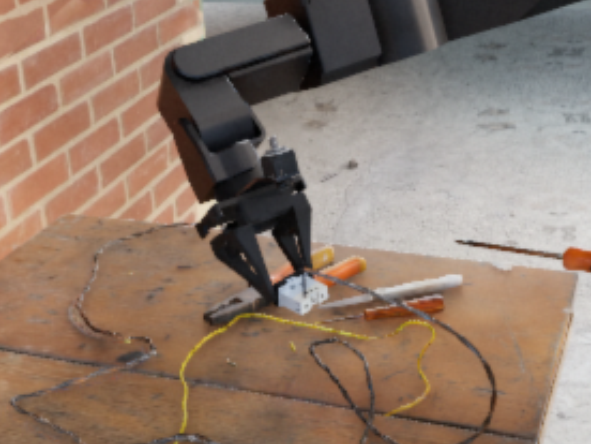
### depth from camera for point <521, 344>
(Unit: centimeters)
109.9

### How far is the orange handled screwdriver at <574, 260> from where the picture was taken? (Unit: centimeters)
88.6

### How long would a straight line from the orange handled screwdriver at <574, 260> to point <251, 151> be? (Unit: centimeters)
32.0

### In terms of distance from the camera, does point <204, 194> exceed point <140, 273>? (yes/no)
No

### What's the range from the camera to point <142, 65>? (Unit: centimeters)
206.5

